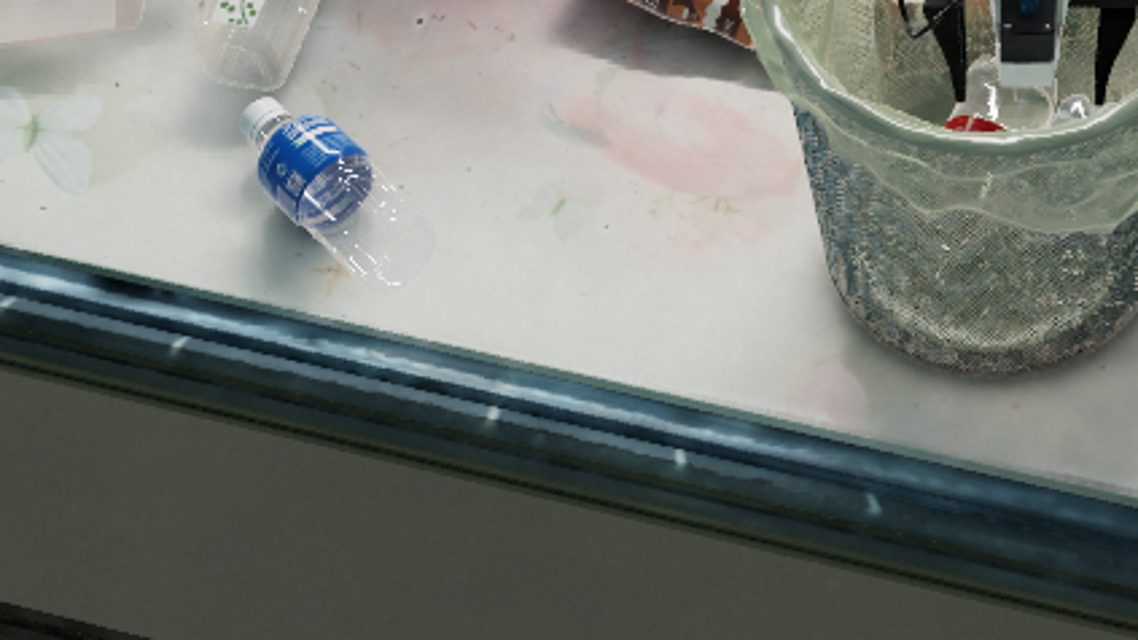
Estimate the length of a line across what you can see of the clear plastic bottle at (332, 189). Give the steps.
Actual size ≈ 14.4 cm
Opposite edges: (266, 123), (416, 273)
Size in the image = sqrt((416 - 266)^2 + (273 - 123)^2) = 212 px
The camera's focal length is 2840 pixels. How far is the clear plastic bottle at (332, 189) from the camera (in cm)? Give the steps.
Depth = focal length * actual size / size in the image = 2840 * 14.4 / 212 = 192.9 cm
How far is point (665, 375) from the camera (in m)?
1.77
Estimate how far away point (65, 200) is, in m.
1.88
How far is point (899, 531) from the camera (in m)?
1.71
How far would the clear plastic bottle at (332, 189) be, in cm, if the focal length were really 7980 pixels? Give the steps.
Depth = focal length * actual size / size in the image = 7980 * 14.4 / 212 = 542.0 cm
